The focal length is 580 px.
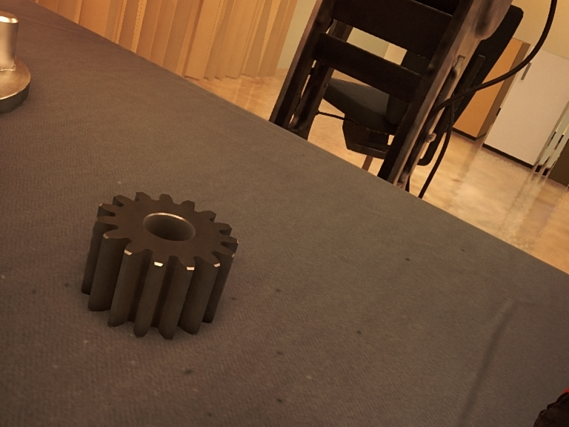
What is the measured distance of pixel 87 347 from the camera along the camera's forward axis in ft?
0.508

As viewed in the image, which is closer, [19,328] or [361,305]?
[19,328]

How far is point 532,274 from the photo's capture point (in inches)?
11.78

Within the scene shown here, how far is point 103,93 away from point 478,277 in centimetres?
22.5

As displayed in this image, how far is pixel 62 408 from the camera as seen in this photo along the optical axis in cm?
13.5

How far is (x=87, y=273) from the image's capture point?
17.0cm

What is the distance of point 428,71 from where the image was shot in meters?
0.604

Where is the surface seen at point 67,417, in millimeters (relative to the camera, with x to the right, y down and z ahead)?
(-50, 47, 134)

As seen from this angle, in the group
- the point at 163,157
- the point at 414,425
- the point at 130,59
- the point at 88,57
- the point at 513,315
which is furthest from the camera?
the point at 130,59

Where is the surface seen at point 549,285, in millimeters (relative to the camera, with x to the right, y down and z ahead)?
(134, 36, 294)

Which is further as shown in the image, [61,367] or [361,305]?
[361,305]

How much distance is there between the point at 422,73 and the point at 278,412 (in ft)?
6.148

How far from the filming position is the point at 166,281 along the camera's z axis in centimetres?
16.3

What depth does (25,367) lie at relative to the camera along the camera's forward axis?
14.3 cm

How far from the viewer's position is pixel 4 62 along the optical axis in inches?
11.44

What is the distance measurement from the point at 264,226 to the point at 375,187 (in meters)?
0.111

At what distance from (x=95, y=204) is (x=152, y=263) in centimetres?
7.7
